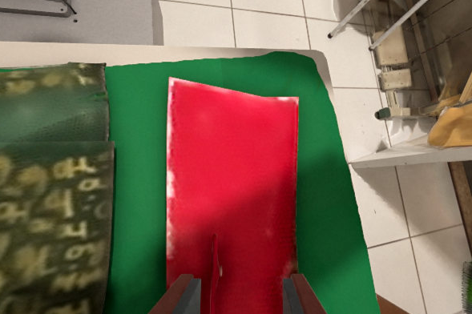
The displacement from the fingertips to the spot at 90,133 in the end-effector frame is 0.07 meters to the left, 0.06 meters up and 0.02 meters forward.
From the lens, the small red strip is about 0.08 meters away.
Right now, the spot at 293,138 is 0.08 meters from the gripper tips.
